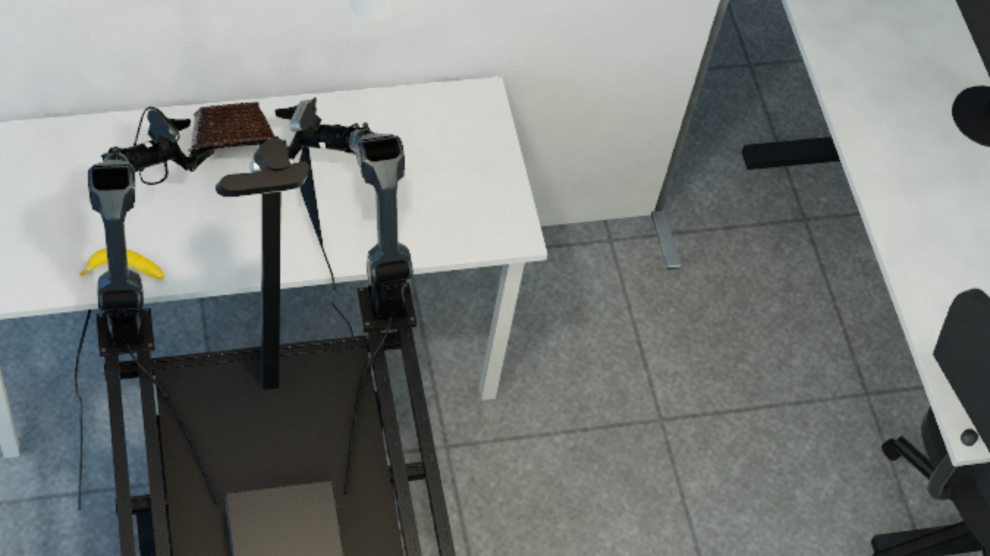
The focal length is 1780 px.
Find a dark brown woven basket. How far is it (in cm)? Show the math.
Pixel: (235, 116)
Opposite edges: (228, 104), (233, 146)
Apparent size = sqrt((233 - 228)^2 + (146 - 104)^2) = 42 px
Actual size ≈ 10.0 cm
Distance = focal length * actual size / apparent size = 1780 * 10.0 / 42 = 423.8 cm
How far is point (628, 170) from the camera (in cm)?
506.4
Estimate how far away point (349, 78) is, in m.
4.50
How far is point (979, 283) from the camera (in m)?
4.33
